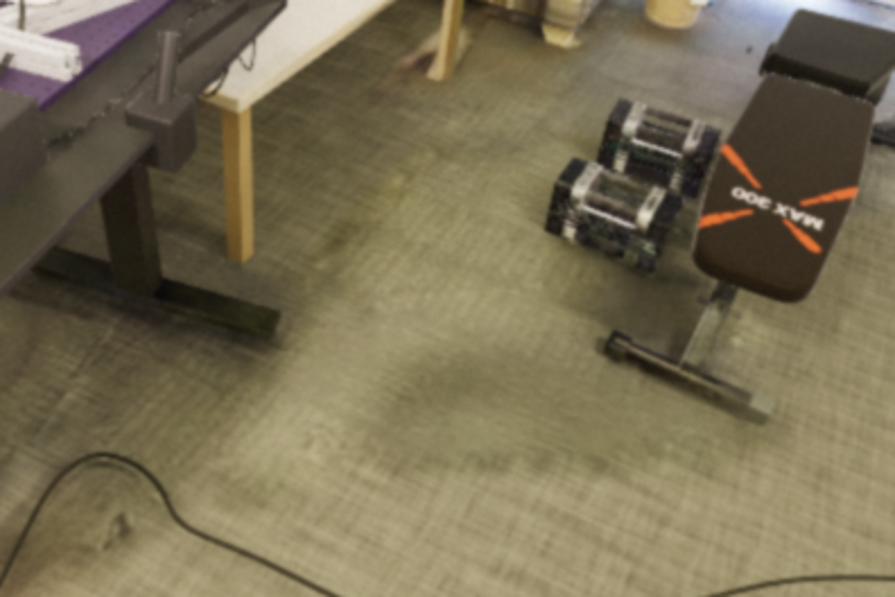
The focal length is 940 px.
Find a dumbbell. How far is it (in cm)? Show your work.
Pixel: (572, 186)
Edges: (554, 190), (671, 237)
Size in the image = √((671 − 554)² + (237 − 190)²) = 126 px
True size ≈ 31.2 cm
Distance from the camera = focal length × true size / size in the image = 940 × 31.2 / 126 = 232.8 cm
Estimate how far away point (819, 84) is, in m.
2.398
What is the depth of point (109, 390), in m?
1.878
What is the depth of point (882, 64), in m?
2.445
